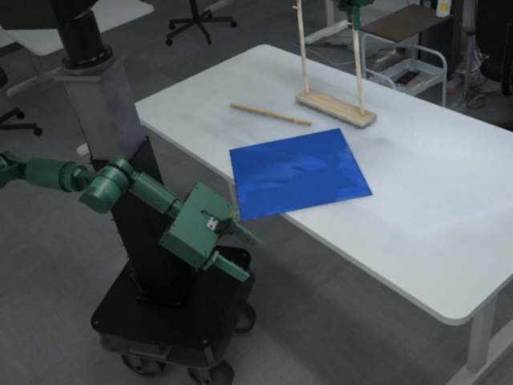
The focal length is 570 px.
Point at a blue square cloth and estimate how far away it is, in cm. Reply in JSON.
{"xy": [275, 191], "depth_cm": 176.8}
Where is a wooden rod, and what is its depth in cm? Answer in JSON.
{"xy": [260, 111], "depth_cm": 215.7}
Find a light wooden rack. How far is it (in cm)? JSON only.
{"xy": [357, 119], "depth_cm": 198.2}
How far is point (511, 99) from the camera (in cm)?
337.3
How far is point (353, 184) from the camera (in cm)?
173.6
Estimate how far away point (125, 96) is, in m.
1.57
